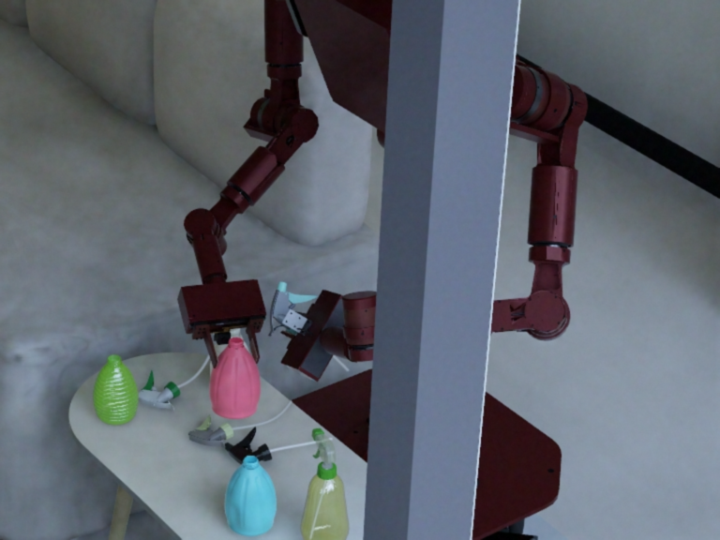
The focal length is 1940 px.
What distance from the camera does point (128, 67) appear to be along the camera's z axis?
4.595 meters

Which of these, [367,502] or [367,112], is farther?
[367,112]

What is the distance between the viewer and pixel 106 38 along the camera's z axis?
4.638 meters

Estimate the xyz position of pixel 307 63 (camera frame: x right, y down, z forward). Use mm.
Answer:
(-108, -429, 4027)

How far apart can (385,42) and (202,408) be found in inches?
34.82

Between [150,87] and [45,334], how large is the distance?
3.012ft

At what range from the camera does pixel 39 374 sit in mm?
3813

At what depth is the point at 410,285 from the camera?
4.925 feet

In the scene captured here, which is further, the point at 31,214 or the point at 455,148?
the point at 31,214

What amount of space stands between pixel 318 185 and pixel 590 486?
87.7 cm

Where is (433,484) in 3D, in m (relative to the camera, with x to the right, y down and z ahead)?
(0.061, 0.177, 1.599)

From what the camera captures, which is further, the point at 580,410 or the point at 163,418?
the point at 580,410

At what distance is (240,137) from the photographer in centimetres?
423.4

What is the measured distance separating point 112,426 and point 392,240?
7.174 ft

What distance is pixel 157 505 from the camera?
341.3cm

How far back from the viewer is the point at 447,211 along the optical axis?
1462 millimetres

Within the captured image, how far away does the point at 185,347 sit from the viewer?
399.0 centimetres
